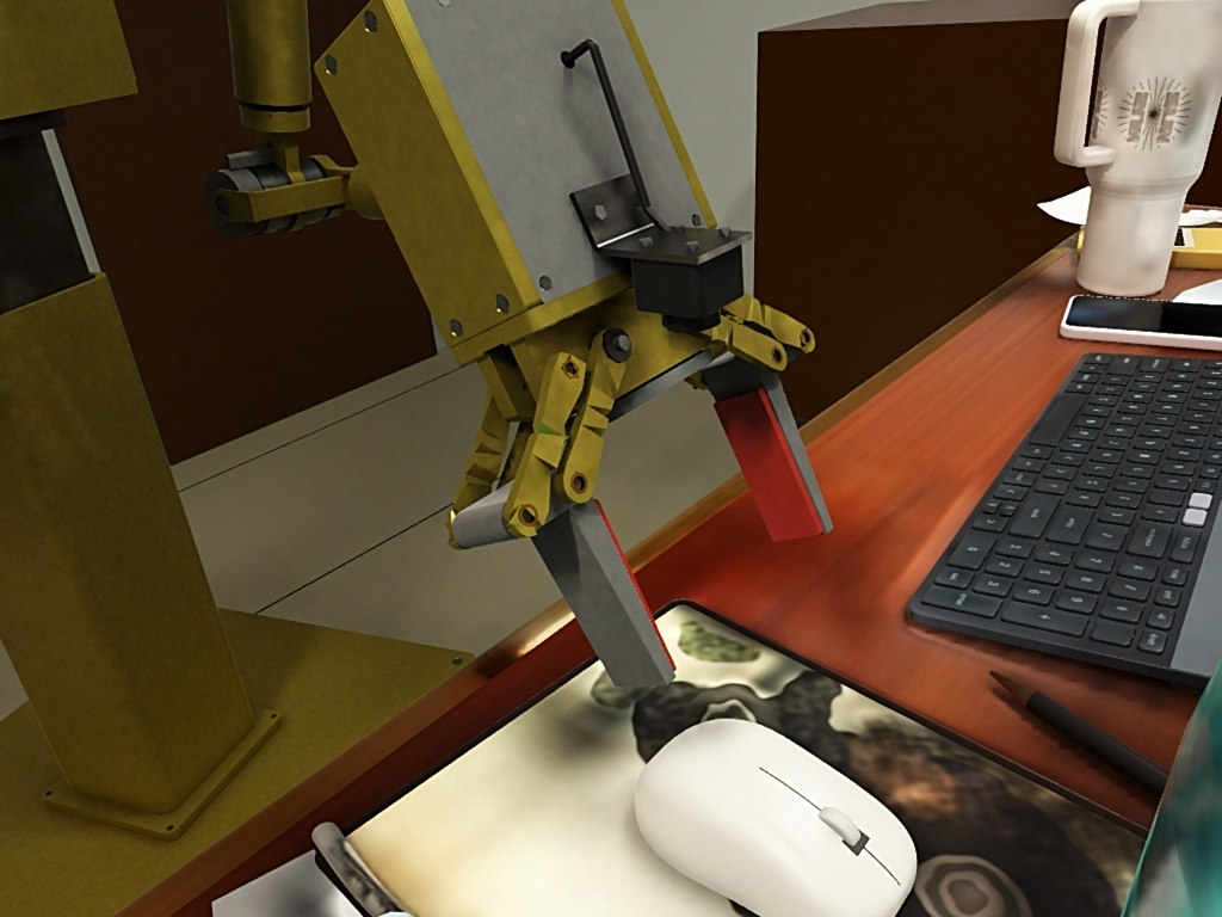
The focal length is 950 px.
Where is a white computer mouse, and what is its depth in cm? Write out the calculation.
Position in the image: (693, 806)
Endpoints: (653, 757), (900, 905)
Span in pixels = sqrt((900 - 653)^2 + (905 - 757)^2) = 288 px
Physical span: about 9.6 cm
Distance from the camera = focal length * physical span / span in pixels = 950 * 9.6 / 288 = 31.7 cm
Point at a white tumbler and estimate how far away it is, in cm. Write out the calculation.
Position in the image: (1142, 149)
Endpoints: (1056, 135), (1206, 152)
Span in pixels = sqrt((1206 - 1056)^2 + (152 - 135)^2) = 151 px
Physical span: about 11.7 cm
Distance from the camera = focal length * physical span / span in pixels = 950 * 11.7 / 151 = 73.6 cm
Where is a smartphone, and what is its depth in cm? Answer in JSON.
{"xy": [1197, 333], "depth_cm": 70.6}
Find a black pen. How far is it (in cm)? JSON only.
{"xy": [1155, 780], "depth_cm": 34.7}
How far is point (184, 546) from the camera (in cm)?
93.2
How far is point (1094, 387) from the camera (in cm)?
64.3
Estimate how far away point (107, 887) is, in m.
0.89
